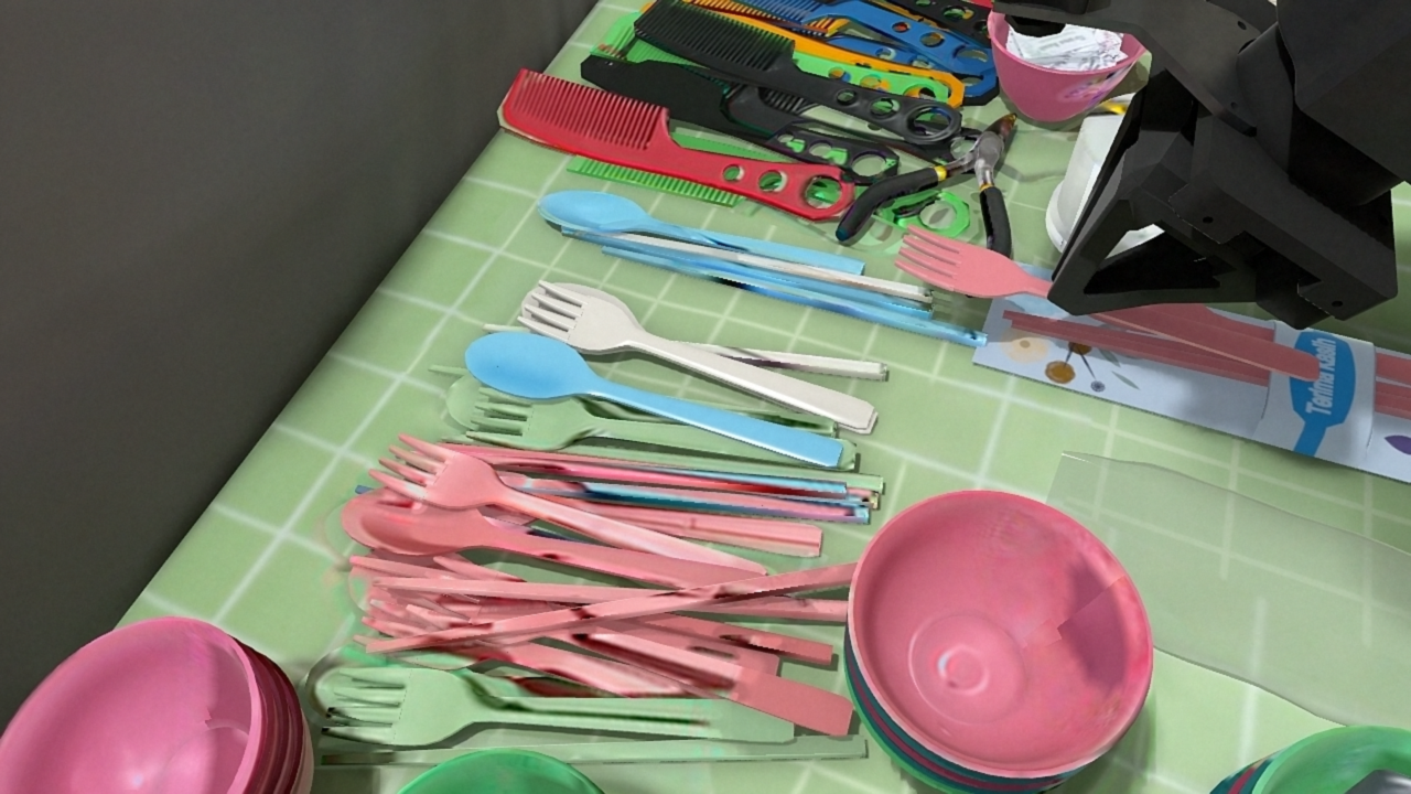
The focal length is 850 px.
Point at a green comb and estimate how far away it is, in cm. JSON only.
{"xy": [851, 70], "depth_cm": 47.0}
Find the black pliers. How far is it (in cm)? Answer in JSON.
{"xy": [978, 160], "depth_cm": 41.7}
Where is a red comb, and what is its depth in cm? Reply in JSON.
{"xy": [567, 103], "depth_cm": 47.6}
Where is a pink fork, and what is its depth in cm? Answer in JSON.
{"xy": [972, 268], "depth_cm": 34.3}
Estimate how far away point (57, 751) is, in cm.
25.3
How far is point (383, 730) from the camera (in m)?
0.293
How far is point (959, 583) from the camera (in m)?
0.265
